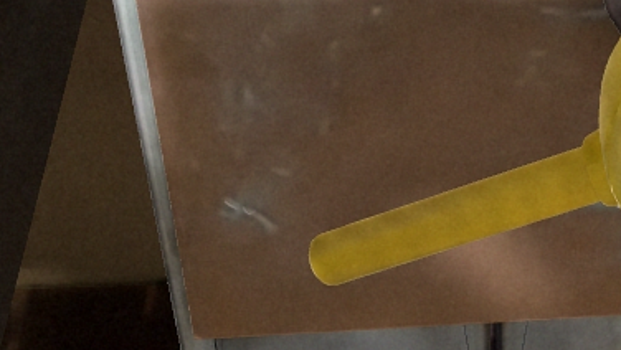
(1) Guess how far the spot at <415, 174> is from the lens. Reply in plain English.
Solution: Looking through the camera, the spot at <415, 174> is about 36.6 cm away.
(2) How far from the camera would you say the spot at <71, 268> is? Reply in plain English.
Solution: Relative to the camera, the spot at <71, 268> sits at a depth of 137.0 cm.
(3) The spot at <203, 25> and the spot at <512, 58>: distance? Reply in plain English.
Solution: distance from the spot at <203, 25> to the spot at <512, 58> is roughly 7.9 cm
(4) How much is the distance from the spot at <71, 268> to the spot at <194, 10>? Reply in plain English.
Solution: The Euclidean distance from the spot at <71, 268> to the spot at <194, 10> measures 106.6 cm.
(5) Which is farther away in this picture, the spot at <194, 10> or the spot at <103, 335>? Reply in plain English.
Solution: Measured from the camera, the farther of the spot at <194, 10> and the spot at <103, 335> is the spot at <103, 335>.
(6) Estimate depth: the spot at <512, 58>. Reply in plain English.
Solution: Seen from the camera, the spot at <512, 58> lies at a depth of 34.4 cm.
(7) Guess how far the spot at <203, 25> is from the lens. Reply in plain English.
Solution: From the viewpoint of this photo, the spot at <203, 25> is 33.7 cm away.
(8) Find the depth of the spot at <466, 268>. Reply in plain English.
Solution: Measured from the camera, the spot at <466, 268> is 38.7 cm away.
